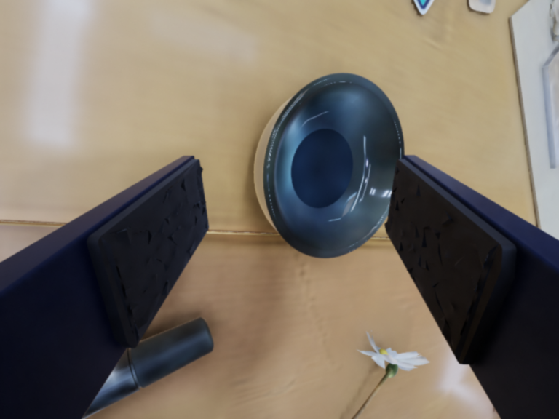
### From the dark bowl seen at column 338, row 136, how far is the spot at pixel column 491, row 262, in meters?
0.127 m.

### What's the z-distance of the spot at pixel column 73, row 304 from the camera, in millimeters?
43 mm.

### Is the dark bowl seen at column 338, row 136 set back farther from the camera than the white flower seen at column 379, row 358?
No.

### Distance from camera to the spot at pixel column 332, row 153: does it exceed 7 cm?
Yes.

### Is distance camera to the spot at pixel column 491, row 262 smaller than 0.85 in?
No.

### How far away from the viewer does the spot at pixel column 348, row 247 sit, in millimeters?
156 mm.

